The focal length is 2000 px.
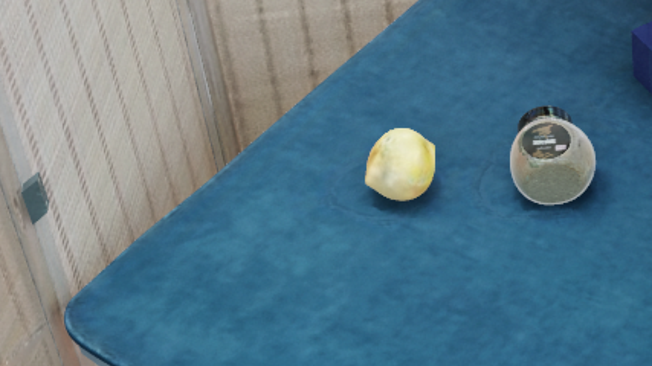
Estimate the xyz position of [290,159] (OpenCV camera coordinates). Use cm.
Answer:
(-3.9, -2.7, 223.8)

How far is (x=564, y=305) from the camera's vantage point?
6.636 feet

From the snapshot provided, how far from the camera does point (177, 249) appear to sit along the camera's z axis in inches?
85.07

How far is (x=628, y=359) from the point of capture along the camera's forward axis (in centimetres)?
196.0

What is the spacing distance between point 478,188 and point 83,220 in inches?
18.38

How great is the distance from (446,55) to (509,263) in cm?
34.6

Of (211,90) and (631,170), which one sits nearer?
(631,170)

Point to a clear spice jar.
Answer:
(553,153)

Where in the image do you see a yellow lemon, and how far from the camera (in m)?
(400, 148), 2.121 m

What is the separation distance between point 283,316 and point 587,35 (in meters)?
0.530

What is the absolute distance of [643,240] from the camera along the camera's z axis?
2.072 meters

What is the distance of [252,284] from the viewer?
2.107 meters

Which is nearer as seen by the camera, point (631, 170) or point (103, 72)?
point (631, 170)

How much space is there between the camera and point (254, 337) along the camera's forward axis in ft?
6.733

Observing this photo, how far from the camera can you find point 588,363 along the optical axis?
1.964 metres

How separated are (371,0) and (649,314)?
763 mm

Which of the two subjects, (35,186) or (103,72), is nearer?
(35,186)

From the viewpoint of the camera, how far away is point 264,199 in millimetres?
2198

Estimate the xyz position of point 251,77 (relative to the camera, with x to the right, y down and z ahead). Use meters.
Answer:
(-0.099, -0.140, 2.640)
